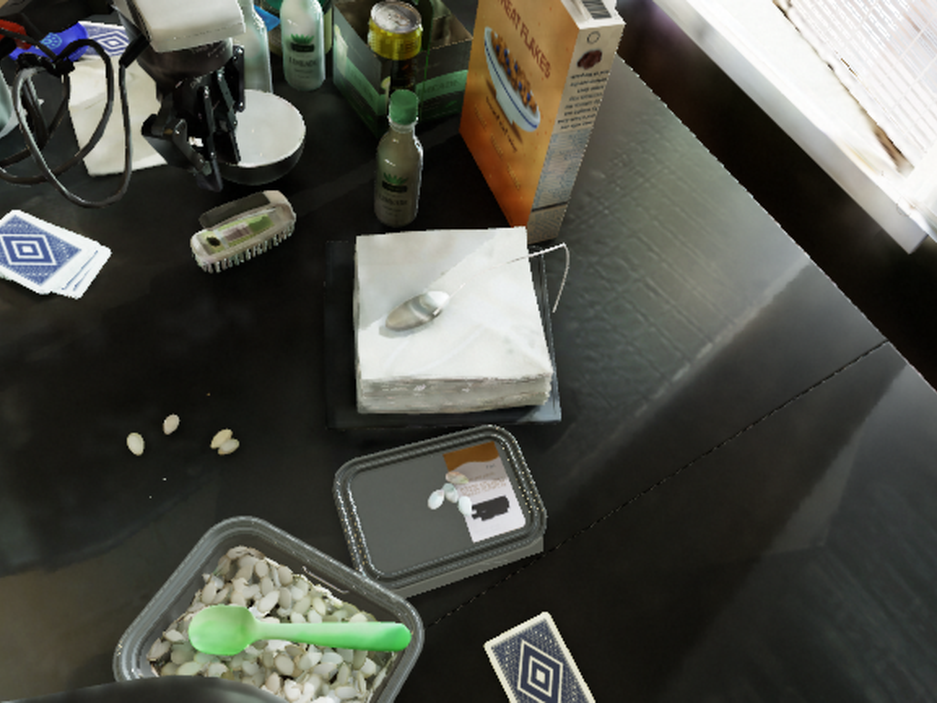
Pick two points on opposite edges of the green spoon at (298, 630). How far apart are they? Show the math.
Real span ~ 15.8 cm
Edges: (189, 630), (409, 630)
Apparent span = 409 - 189 = 220 px
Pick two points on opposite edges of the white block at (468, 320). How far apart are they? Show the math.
Real span ~ 17.0 cm
Edges: (354, 325), (540, 317)
Apparent span = sqrt((540 - 354)**2 + (325 - 317)**2) = 186 px
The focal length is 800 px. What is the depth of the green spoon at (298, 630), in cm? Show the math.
Distance = focal length * real span / apparent span = 800 * 15.8 / 220 = 57.5 cm
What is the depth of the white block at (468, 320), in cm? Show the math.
Distance = focal length * real span / apparent span = 800 * 17.0 / 186 = 73.1 cm
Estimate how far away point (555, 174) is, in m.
0.836
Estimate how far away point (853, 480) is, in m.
0.842
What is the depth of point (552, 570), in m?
0.719
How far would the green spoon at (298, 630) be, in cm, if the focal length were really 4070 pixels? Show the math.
Distance = focal length * real span / apparent span = 4070 * 15.8 / 220 = 292.3 cm
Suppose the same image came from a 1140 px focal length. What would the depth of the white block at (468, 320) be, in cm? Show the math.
Distance = focal length * real span / apparent span = 1140 * 17.0 / 186 = 104.2 cm
